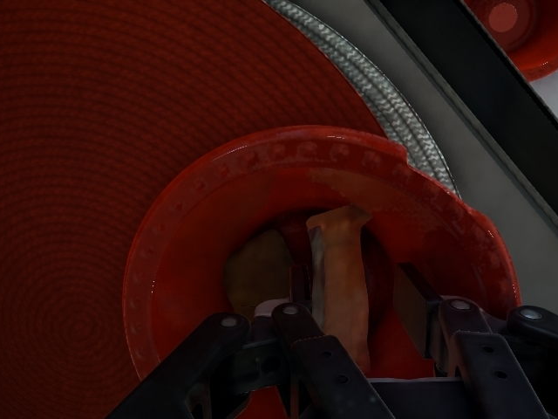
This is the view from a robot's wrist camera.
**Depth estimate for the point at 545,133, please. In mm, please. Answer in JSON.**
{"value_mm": 192}

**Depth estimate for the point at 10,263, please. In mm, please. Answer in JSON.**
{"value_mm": 211}

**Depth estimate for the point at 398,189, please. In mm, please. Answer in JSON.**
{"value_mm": 134}

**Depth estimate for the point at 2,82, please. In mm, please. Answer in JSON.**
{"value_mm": 192}

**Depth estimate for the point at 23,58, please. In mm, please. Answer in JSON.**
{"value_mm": 189}

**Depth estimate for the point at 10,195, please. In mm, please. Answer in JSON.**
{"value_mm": 204}

